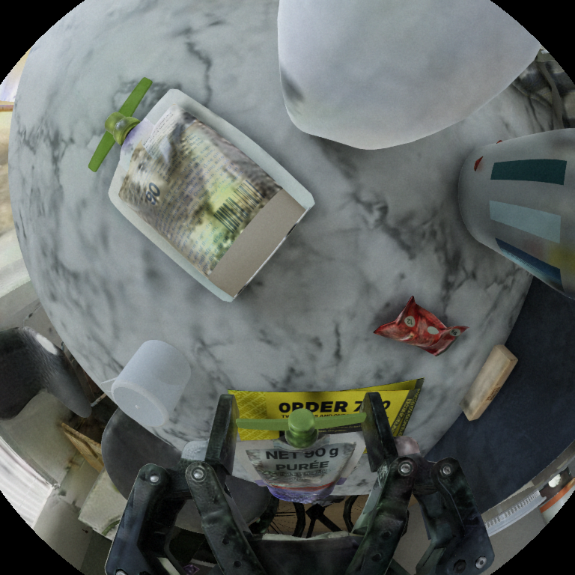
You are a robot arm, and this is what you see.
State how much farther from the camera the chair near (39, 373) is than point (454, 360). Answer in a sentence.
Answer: I'd say 48.6 centimetres.
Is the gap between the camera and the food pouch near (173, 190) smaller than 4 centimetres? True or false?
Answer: false
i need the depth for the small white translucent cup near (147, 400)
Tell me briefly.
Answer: About 11.9 centimetres from the camera.
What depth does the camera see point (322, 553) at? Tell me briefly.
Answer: Maybe 4.5 centimetres.
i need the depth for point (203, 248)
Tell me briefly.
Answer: Roughly 10.1 centimetres.
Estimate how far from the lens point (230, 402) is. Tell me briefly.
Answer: 10.3 centimetres.
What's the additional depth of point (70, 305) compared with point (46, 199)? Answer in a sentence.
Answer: It's 3.6 centimetres deeper.
